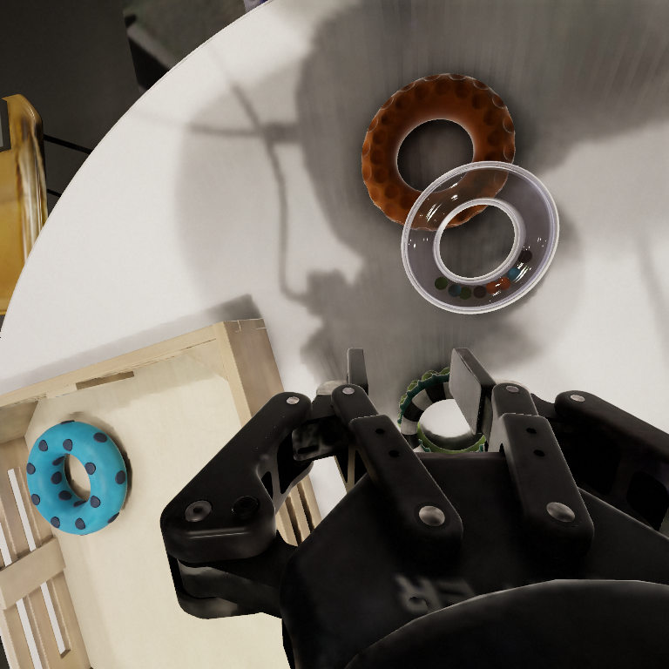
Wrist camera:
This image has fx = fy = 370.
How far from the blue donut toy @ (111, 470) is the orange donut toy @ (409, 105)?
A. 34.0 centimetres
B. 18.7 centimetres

A.

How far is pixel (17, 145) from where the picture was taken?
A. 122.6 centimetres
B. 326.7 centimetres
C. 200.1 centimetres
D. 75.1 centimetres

D.

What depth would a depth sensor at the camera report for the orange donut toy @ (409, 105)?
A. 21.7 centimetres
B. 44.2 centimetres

A.

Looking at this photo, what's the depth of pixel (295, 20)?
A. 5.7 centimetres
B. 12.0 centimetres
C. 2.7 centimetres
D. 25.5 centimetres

D.

